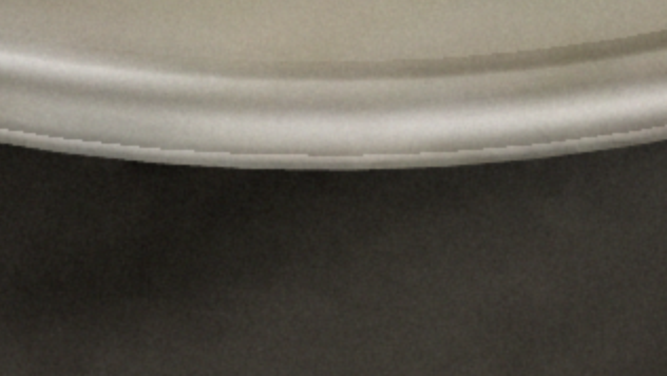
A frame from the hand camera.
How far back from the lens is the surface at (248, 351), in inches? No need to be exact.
6 in.
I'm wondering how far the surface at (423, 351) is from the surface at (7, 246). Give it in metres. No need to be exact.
0.04 m.
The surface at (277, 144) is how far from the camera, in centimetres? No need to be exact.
11 cm.
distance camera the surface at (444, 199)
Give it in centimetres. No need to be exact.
16 cm.
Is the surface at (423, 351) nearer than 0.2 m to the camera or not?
Yes.
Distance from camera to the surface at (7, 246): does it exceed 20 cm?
No.
